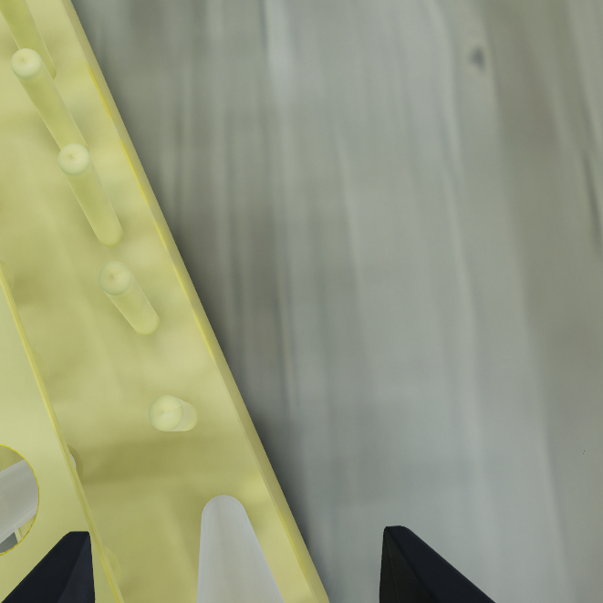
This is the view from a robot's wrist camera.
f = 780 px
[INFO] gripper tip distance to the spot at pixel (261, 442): 14.4 cm
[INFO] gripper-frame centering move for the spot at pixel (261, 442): 1.3 cm to the right / 6.9 cm down
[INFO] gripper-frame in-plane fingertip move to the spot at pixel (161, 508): 1.8 cm to the left / 8.0 cm down
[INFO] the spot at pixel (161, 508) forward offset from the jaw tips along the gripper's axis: 10.9 cm
